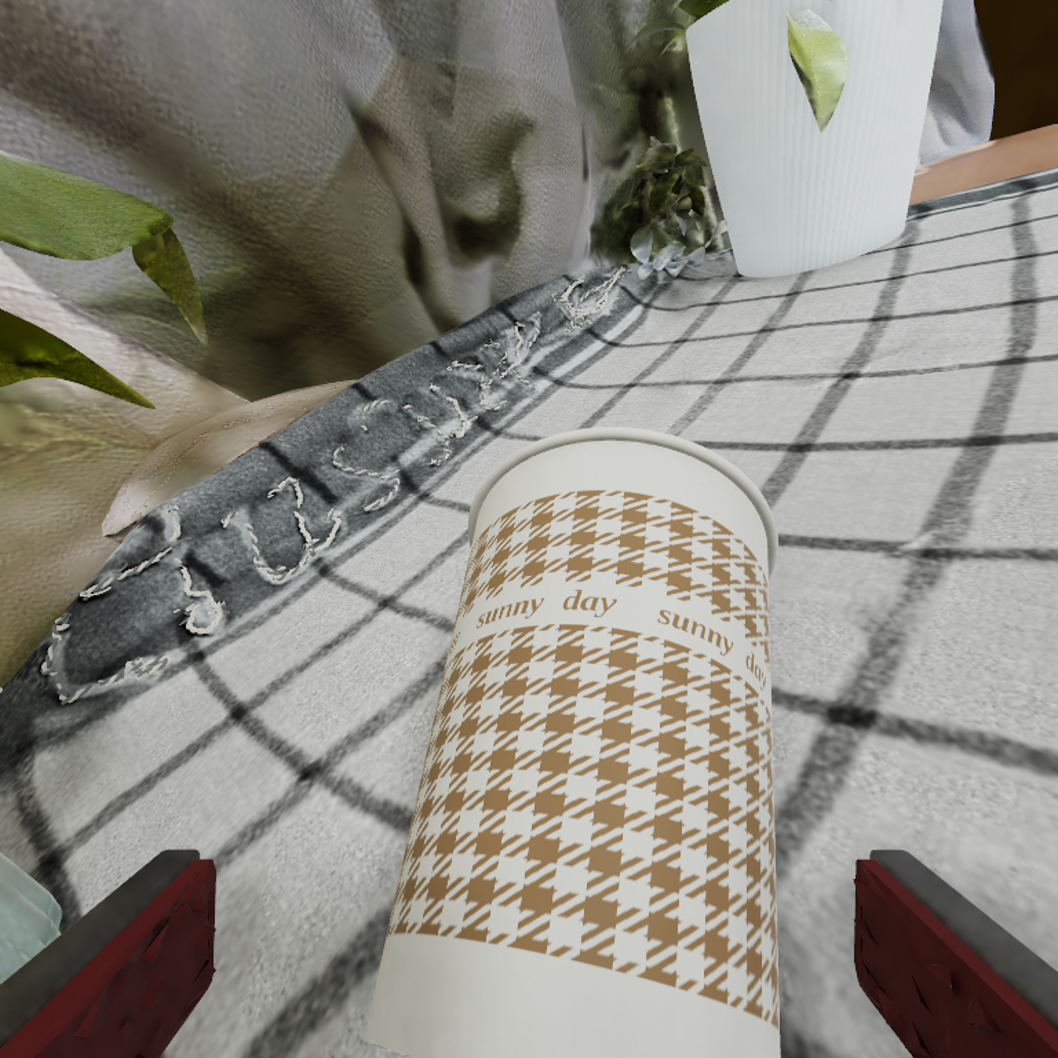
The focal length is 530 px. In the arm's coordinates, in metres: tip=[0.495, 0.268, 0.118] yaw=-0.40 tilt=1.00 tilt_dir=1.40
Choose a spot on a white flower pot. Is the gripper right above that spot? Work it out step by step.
White flower pot: pixel (812, 192)
Going straight down, the gripper lands at: (606, 1006)
Gap right in the image ≈ 0.192 m
Gap up in the image ≈ 0.370 m
Image right, in the arm's axes = (cos(yaw), sin(yaw)) = (cos(-0.40), sin(-0.40)) = (0.921, -0.389)
Image up, in the arm's axes = (-sin(yaw), cos(yaw)) = (0.389, 0.921)
Move = gap right × image right + gap up × image up = 0.192 × (0.921, -0.389) + 0.370 × (0.389, 0.921) = (0.321, 0.266) m
New position = tip + move = (0.495, 0.268) + (0.321, 0.266) = (0.816, 0.534) m
Length of the move = √(0.321² + 0.266²) = 0.417 m
Lined up (within 0.02 m)? 0.417 ≥ 0.02, so no
